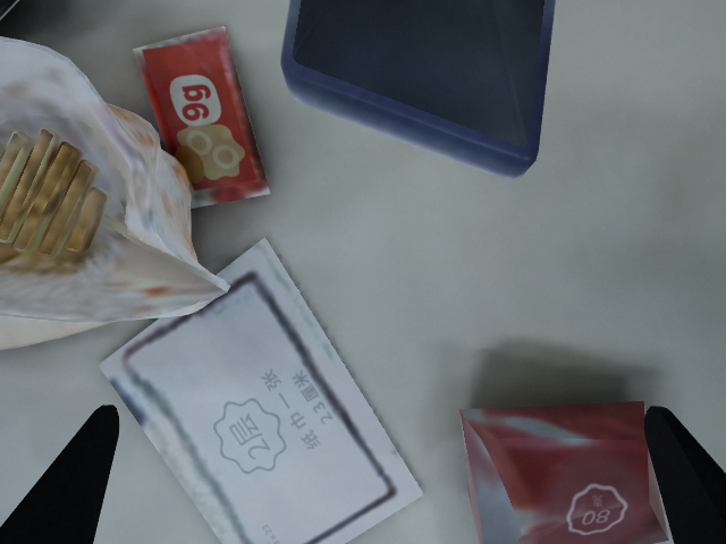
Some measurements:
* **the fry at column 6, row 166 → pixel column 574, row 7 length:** 28.6 centimetres
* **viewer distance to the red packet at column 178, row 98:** 31.0 centimetres
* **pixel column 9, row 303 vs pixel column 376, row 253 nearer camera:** Pixel column 9, row 303
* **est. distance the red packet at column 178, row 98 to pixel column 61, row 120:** 5.6 centimetres
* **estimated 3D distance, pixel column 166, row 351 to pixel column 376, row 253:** 12.9 centimetres
